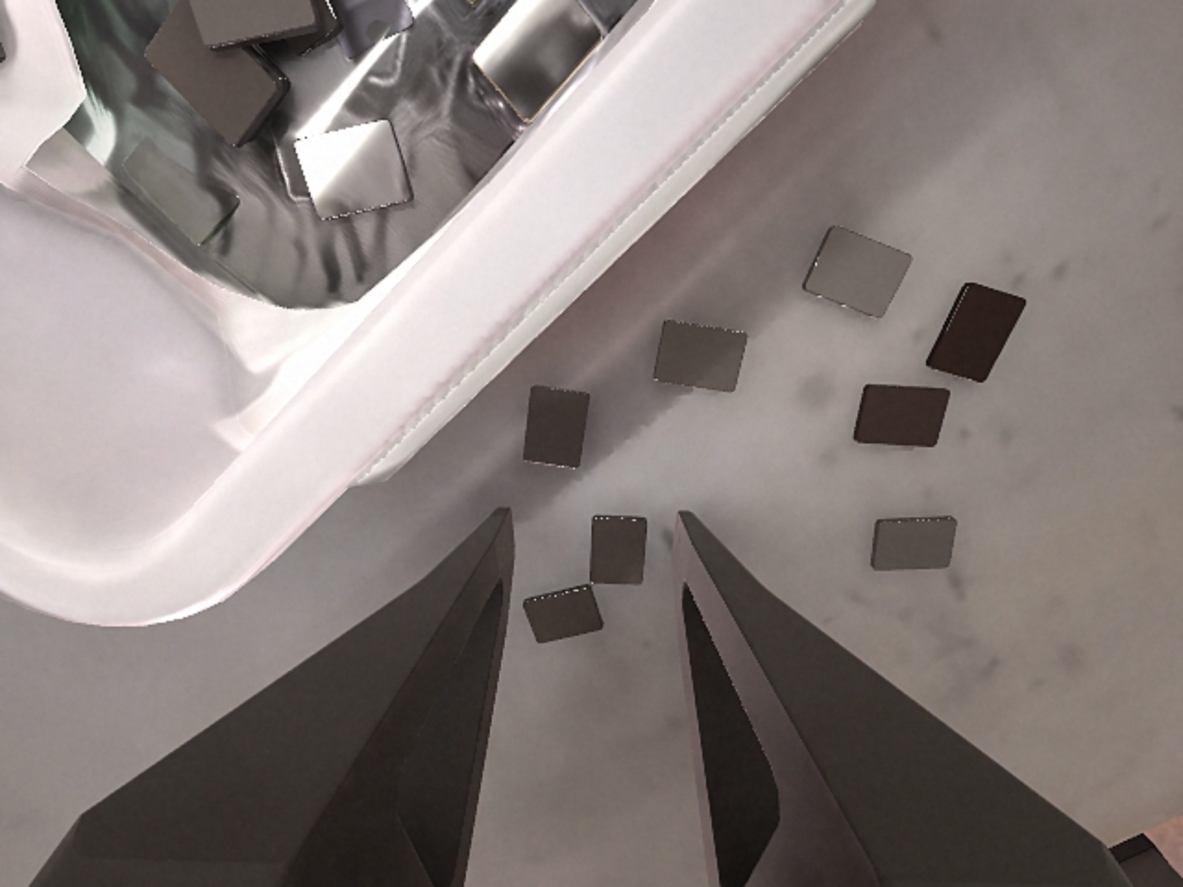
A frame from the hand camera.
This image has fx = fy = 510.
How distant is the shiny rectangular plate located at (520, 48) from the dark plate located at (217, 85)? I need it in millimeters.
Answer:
Roughly 51 mm
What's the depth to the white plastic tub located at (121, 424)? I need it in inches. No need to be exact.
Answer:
Roughly 3 in
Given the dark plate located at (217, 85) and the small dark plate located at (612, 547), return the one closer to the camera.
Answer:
The dark plate
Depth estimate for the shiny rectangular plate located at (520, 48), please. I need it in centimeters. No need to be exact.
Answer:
Roughly 8 cm
